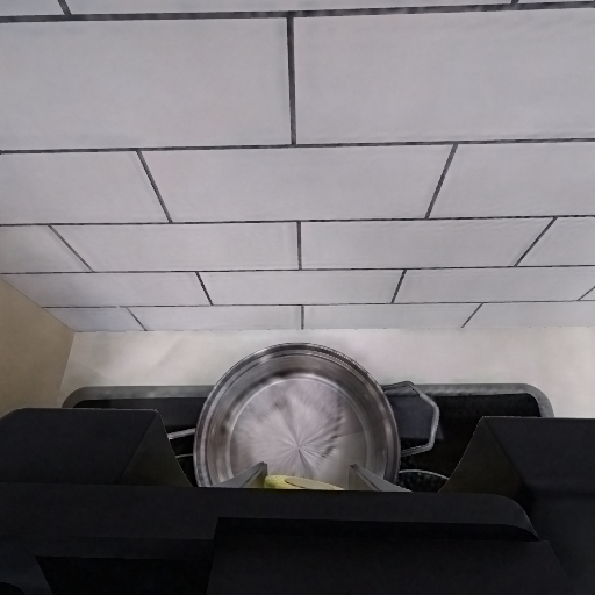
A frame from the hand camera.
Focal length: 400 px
So how far away from us is point 554,264 in this picture, in meters?
0.185 m
Under 0.083 m from the camera, point 55,287?
no
How far from point 119,394 is point 518,246, in meters?
0.222 m
What's the depth of point 457,227 in this frame, in meters?
0.160 m
Camera-to-point 113,62 range, in meters?
0.101 m
